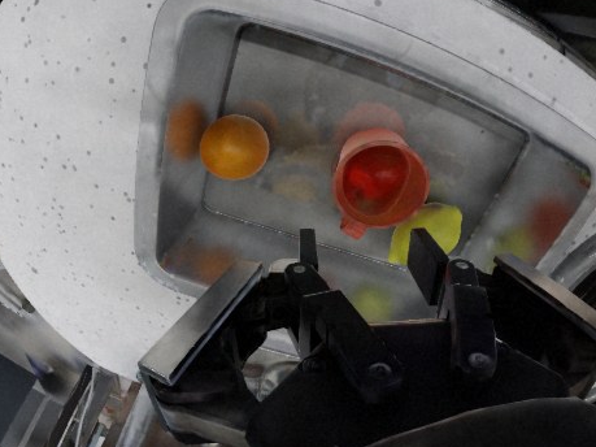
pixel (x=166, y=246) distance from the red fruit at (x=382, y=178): 14 centimetres
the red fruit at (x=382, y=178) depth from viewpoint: 18 centimetres
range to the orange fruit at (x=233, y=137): 19 centimetres
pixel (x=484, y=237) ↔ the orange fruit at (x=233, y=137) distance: 19 centimetres
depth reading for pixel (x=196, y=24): 14 centimetres
